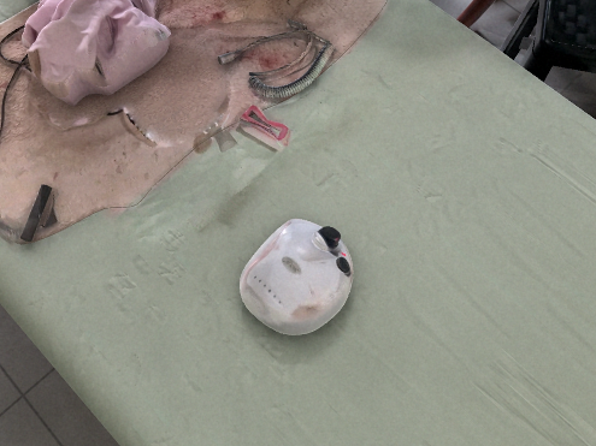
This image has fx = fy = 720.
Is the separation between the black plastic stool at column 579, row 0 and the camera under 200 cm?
Yes
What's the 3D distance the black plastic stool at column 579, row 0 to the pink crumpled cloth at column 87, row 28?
94.7 cm
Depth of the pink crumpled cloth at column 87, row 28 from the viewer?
100.6 cm
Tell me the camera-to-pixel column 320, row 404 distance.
88.7 cm
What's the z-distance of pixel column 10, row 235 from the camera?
99.3 cm
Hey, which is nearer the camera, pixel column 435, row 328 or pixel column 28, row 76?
Pixel column 435, row 328
